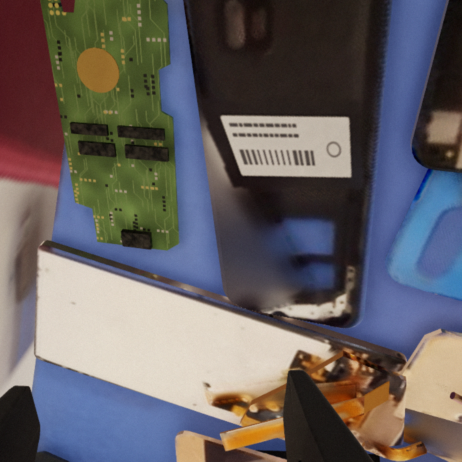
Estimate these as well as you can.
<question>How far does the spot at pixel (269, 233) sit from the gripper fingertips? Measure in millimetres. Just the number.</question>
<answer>89</answer>
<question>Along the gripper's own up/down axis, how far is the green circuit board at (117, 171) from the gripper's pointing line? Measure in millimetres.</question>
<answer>up 1</answer>
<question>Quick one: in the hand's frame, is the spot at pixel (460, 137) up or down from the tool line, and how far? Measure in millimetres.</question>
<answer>up 27</answer>
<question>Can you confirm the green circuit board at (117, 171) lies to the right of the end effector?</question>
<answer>No</answer>
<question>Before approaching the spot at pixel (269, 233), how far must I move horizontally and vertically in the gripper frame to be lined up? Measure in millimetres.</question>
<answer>right 32, down 15</answer>
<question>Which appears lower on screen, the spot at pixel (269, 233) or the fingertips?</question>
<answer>The fingertips</answer>
